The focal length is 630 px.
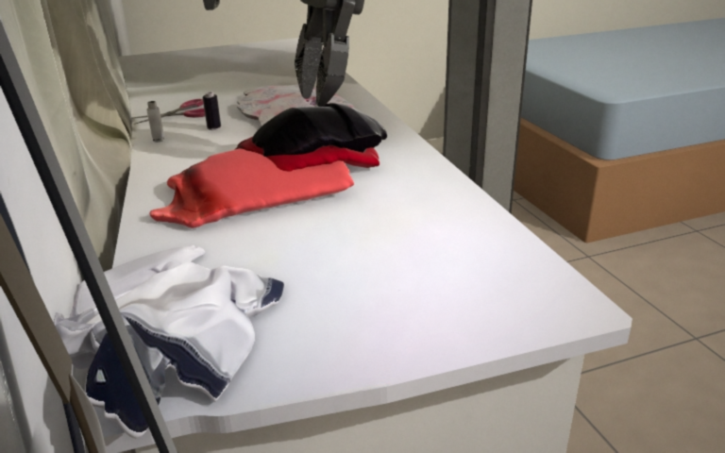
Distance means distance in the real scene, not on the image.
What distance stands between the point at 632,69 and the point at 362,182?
1.776 meters

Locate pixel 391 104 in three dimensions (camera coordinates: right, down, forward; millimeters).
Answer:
(123, -520, 2676)

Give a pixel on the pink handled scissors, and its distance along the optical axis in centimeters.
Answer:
(185, 105), 112.3 centimeters

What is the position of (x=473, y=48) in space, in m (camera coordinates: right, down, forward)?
(0.202, -0.324, 1.144)

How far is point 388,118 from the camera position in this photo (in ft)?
3.479

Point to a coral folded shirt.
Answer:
(247, 180)

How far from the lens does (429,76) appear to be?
2680mm

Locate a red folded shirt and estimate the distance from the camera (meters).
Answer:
(353, 157), 0.837 meters

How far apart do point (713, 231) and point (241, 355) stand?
2113 mm

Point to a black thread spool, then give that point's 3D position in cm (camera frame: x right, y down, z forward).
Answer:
[214,125], at (-24.0, -16.5, 102.2)

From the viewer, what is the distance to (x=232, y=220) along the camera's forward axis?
2.467ft

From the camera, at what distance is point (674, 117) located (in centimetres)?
203.2

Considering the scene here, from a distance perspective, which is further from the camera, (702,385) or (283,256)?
(702,385)

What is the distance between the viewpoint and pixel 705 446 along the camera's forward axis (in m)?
1.363

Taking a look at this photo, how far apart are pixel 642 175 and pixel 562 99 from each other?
36.3 cm

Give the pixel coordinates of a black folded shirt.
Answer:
(357, 132)

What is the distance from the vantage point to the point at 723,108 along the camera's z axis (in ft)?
6.854

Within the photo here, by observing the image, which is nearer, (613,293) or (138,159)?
(138,159)

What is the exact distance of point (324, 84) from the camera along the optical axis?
81.9cm

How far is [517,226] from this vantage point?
2.368ft

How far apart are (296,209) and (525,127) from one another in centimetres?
173.8

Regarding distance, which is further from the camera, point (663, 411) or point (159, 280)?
point (663, 411)
